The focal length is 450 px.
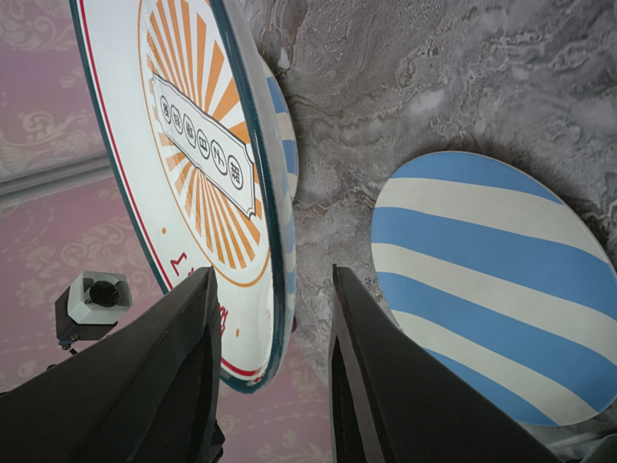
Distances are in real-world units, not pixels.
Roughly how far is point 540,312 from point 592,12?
0.558 feet

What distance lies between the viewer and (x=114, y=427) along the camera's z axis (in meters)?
0.053

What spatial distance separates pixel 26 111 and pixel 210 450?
67.5 cm

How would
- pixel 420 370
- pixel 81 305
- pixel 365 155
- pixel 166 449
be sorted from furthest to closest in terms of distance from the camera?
1. pixel 365 155
2. pixel 81 305
3. pixel 166 449
4. pixel 420 370

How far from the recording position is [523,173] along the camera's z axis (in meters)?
0.248

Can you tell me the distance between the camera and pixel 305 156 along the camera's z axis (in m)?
0.457

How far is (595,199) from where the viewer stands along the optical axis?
0.233 m

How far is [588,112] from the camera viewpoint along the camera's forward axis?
22.1cm

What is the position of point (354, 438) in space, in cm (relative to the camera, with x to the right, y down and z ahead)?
(0.9, 4.1, 8.8)

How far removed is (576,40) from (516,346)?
195 millimetres

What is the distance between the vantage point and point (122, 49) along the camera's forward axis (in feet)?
0.706

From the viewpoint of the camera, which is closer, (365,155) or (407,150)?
(407,150)

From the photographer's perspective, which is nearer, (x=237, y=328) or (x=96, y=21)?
(x=237, y=328)

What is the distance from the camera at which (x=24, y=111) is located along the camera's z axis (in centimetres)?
70.3

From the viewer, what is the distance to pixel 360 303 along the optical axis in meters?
0.084

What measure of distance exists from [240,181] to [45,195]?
0.790 meters

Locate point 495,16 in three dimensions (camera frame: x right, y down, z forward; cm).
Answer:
(10.2, -11.7, 24.3)

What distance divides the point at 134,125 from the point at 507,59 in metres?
0.207

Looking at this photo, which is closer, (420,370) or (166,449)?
(420,370)

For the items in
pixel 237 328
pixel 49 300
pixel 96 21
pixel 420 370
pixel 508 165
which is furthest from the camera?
pixel 49 300

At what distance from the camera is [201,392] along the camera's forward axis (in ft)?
0.318

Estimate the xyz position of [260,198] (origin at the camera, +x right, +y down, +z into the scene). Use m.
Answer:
(-0.016, -0.011, 0.147)

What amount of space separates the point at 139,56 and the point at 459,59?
0.183m
